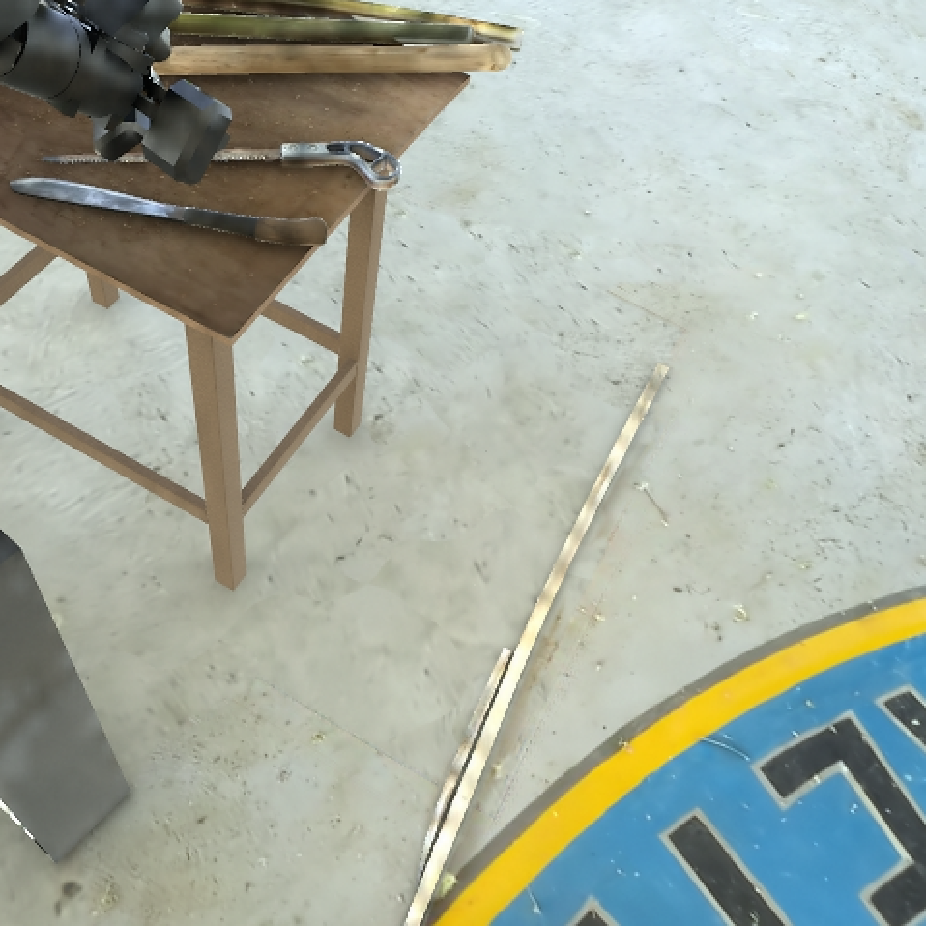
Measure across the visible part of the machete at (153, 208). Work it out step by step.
True span ≈ 35.5 cm
Endpoints: (11, 188), (326, 234)
Span in the image = sqrt((326 - 11)^2 + (234 - 188)^2) = 318 px
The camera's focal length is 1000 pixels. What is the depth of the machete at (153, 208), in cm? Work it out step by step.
Depth = focal length * true span / span in the image = 1000 * 35.5 / 318 = 111.6 cm
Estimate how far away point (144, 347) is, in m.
1.999
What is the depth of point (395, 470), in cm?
190.3
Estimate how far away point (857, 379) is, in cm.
217.8
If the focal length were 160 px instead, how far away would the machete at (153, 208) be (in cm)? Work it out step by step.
Depth = focal length * true span / span in the image = 160 * 35.5 / 318 = 17.9 cm
